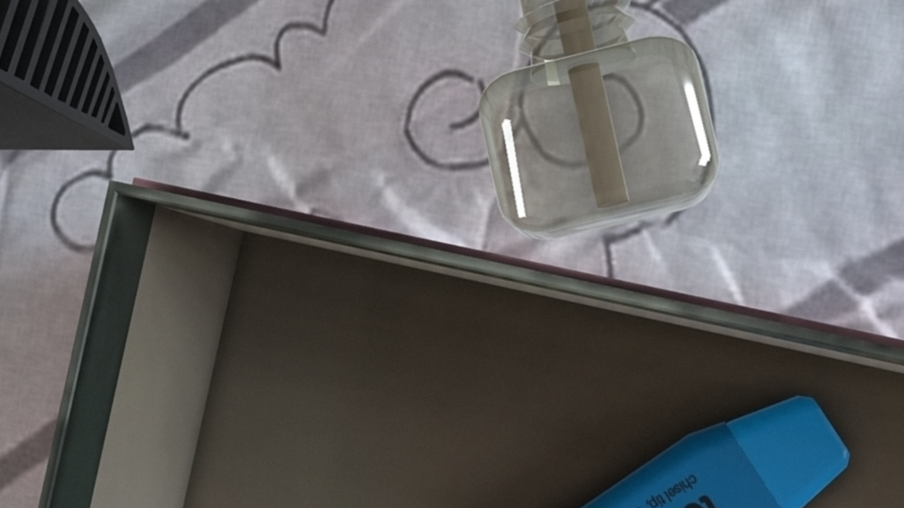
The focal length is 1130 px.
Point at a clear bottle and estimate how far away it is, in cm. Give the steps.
Position in the image: (546, 138)
Edges: (483, 130), (703, 84)
Span in the image = √((703 − 483)² + (130 − 84)²) = 225 px
True span ≈ 4.3 cm
Depth = focal length × true span / span in the image = 1130 × 4.3 / 225 = 21.6 cm
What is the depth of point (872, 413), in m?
0.231
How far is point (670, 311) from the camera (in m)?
0.180
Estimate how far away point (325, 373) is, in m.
0.247
